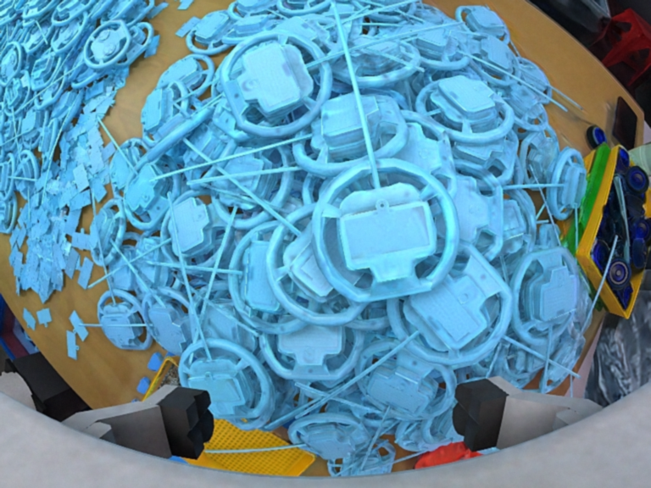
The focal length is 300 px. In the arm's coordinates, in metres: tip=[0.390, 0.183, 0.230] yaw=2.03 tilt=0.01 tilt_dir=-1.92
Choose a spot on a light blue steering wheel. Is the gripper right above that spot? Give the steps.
Light blue steering wheel: at (392, 267)
Spot straight below the gripper: (330, 320)
Error right in the picture ≈ 0.040 m
Error up in the picture ≈ 0.043 m
Picture right, in the arm's axes = (cos(yaw), sin(yaw)) = (cos(2.03), sin(2.03)) = (-0.443, 0.896)
Picture up, in the arm's axes = (-sin(yaw), cos(yaw)) = (-0.896, -0.443)
Move = error right × picture right + error up × picture up = 0.040 × (-0.443, 0.896) + 0.043 × (-0.896, -0.443) = (-0.056, 0.017) m
Target = tip + move = (0.390, 0.183) + (-0.056, 0.017) = (0.334, 0.200) m
Distance to move = √((-0.056)² + 0.017²) = 0.059 m
Lined up (within 0.02 m)? 0.059 ≥ 0.02, so no
